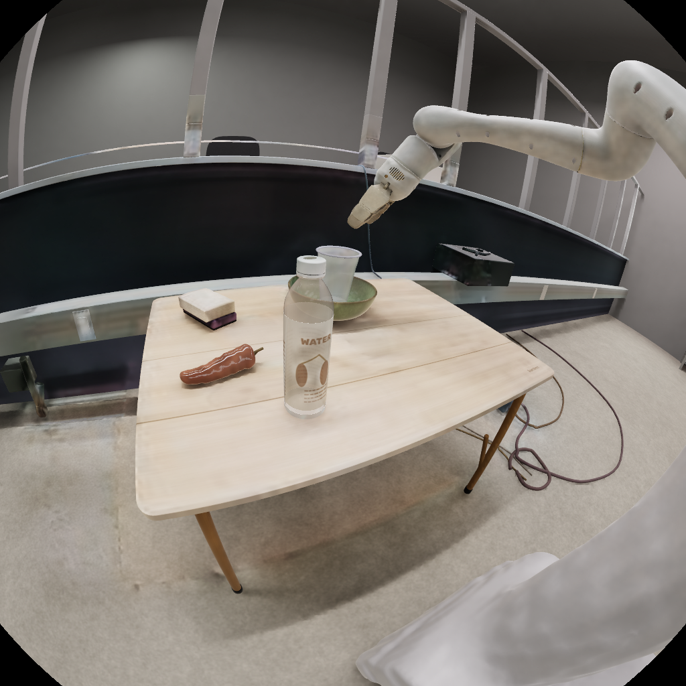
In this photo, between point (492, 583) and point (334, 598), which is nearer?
point (492, 583)

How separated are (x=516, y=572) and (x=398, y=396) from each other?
387 mm

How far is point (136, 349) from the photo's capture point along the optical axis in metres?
0.931

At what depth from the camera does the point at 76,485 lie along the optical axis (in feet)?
1.922

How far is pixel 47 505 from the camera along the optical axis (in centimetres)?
48.8

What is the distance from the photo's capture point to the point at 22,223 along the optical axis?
52.4 cm

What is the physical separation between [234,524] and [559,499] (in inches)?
39.74

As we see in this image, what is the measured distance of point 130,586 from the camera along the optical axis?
417 millimetres

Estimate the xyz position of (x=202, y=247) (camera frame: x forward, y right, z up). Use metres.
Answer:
(0.877, -0.450, 0.306)

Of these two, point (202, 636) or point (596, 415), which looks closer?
point (202, 636)

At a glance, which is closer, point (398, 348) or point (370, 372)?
point (370, 372)

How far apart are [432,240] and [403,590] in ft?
4.151

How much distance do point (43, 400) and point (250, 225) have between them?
102.0cm

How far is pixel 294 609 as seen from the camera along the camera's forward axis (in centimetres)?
47.6

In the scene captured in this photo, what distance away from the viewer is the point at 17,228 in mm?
520

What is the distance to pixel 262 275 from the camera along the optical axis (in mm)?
1017

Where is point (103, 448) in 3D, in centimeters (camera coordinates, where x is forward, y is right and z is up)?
(72.9, -76.9, -33.9)
